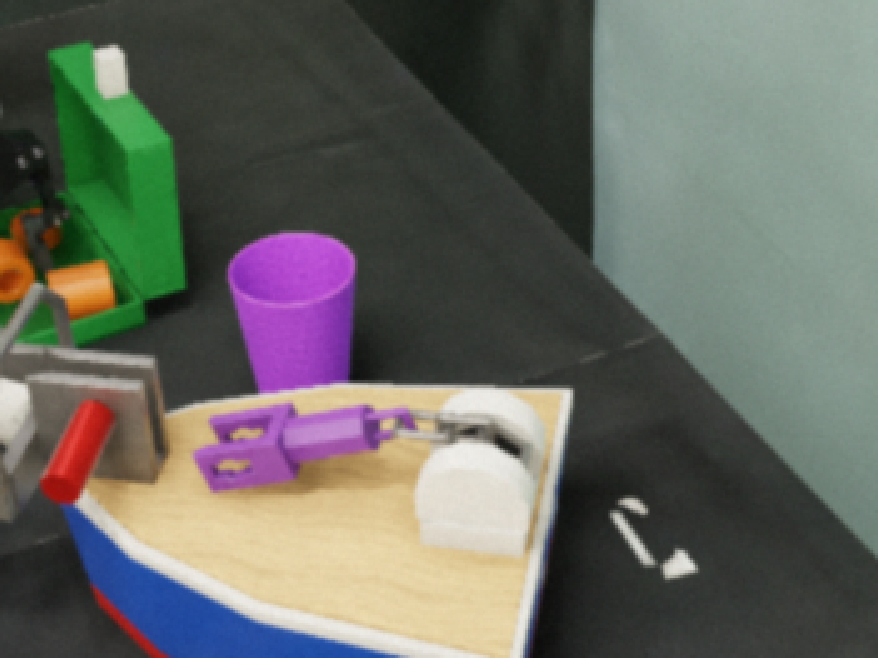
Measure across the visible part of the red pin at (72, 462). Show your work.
True span ≈ 4.6 cm
Endpoints: (54, 500), (102, 403)
Span in pixels = √((102 − 54)² + (500 − 403)²) = 108 px
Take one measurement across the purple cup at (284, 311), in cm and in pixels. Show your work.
True span ≈ 5.5 cm
Endpoints: (240, 318), (352, 302)
Span in pixels = √((352 − 240)² + (318 − 302)²) = 113 px
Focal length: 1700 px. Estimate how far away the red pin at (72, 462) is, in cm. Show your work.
Depth = focal length × true span ÷ span in pixels = 1700 × 4.6 ÷ 108 = 72.4 cm
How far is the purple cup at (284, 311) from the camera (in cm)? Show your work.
Depth = focal length × true span ÷ span in pixels = 1700 × 5.5 ÷ 113 = 82.7 cm
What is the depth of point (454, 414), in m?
0.67
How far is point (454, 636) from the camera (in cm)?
62.7
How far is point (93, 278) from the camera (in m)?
0.94
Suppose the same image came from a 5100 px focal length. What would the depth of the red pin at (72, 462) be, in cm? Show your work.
Depth = focal length × true span ÷ span in pixels = 5100 × 4.6 ÷ 108 = 217.2 cm
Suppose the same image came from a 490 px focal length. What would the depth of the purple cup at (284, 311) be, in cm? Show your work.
Depth = focal length × true span ÷ span in pixels = 490 × 5.5 ÷ 113 = 23.8 cm
